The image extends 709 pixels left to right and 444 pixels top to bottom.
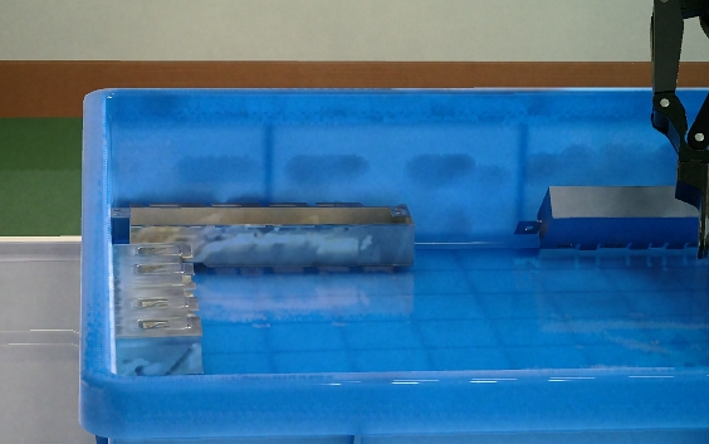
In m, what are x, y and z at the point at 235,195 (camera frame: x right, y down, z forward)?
(-0.054, -0.012, 0.962)

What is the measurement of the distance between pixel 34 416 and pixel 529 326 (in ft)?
0.71

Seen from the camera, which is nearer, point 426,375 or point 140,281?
point 426,375

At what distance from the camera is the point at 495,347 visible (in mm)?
857

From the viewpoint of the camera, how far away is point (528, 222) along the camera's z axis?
966 mm

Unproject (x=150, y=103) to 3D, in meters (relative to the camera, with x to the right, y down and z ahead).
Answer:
(-0.092, -0.053, 0.945)

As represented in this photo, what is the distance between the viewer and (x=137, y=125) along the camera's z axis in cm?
94.7

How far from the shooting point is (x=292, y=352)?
2.777ft

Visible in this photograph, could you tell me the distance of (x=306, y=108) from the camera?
954mm

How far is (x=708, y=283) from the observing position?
36.99 inches

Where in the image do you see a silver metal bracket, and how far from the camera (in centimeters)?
(392, 243), 94.1 centimeters

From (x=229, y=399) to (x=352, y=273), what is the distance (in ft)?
1.04

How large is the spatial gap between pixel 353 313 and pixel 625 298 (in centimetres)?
12.2

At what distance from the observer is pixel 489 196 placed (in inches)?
38.44

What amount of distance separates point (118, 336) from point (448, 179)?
220mm

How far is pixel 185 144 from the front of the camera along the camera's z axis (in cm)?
95.2

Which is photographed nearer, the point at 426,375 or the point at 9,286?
the point at 426,375

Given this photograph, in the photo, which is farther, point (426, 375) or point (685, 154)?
point (685, 154)
